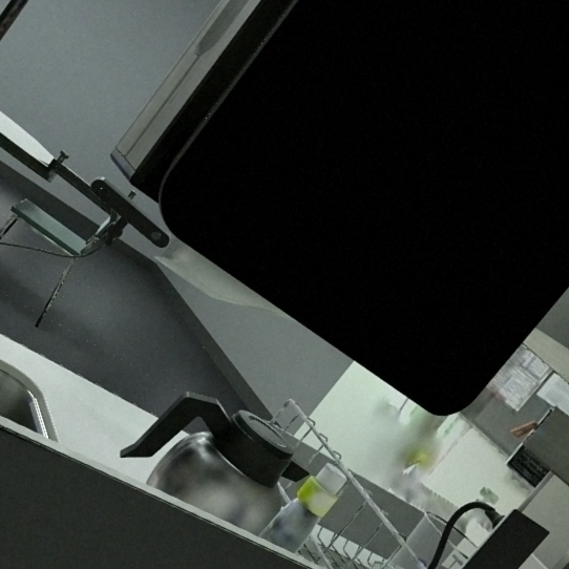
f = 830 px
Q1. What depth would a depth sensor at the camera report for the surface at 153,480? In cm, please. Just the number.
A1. 100.7

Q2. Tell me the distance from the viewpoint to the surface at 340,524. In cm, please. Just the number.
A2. 144.0

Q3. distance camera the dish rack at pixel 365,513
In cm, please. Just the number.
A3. 145.5

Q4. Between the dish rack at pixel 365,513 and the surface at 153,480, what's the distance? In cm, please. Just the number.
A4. 56.4

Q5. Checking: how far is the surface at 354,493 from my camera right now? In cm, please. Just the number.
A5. 142.5

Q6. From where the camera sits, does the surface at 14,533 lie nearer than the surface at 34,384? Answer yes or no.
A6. Yes.

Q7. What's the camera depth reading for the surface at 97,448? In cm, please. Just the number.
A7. 111.5

